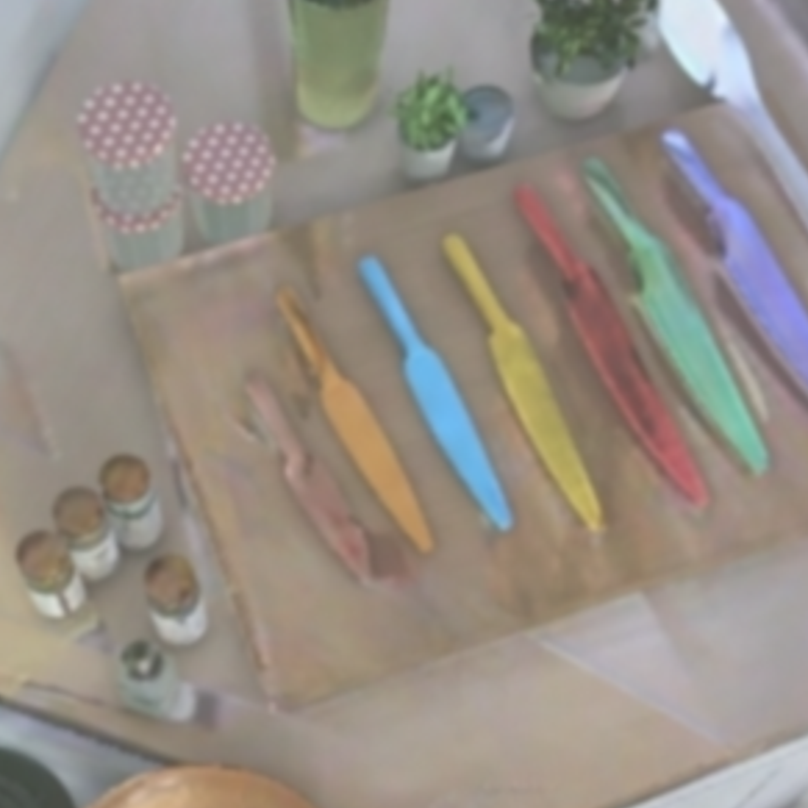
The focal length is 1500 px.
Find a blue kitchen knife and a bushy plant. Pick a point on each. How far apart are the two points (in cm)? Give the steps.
Blue kitchen knife: at (465, 442), depth: about 139.8 cm
Bushy plant: at (592, 40), depth: about 148.9 cm
Offset in the image plane: about 43.5 cm
Depth offset = 148.9 - 139.8 = 9.1 cm
Distance = sqrt(offset in the image plane^2 + depth offset^2) = sqrt(43.5^2 + 9.1^2) = 44.4 cm
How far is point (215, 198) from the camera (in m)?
1.455
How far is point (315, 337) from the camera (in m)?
1.443
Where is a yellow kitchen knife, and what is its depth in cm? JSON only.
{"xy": [540, 417], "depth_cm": 140.1}
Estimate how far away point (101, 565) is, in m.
1.385
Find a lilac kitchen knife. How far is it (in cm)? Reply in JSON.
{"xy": [792, 342], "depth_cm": 140.8}
